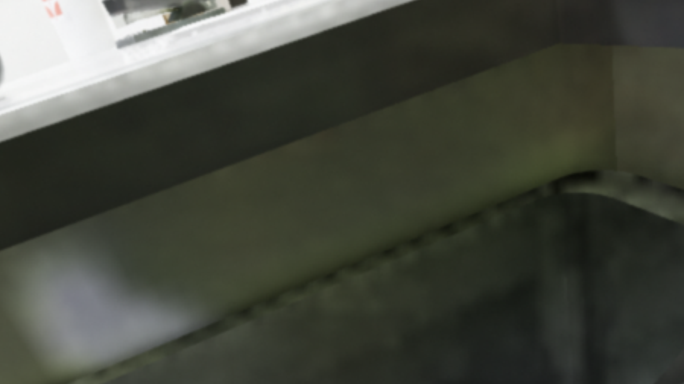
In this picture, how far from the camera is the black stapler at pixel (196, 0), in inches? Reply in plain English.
It's roughly 24.9 inches from the lens.
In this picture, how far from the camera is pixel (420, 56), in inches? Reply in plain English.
It's roughly 6.4 inches from the lens.
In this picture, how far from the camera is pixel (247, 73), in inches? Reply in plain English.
It's roughly 5.8 inches from the lens.
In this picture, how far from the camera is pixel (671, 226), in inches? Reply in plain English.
It's roughly 10.9 inches from the lens.
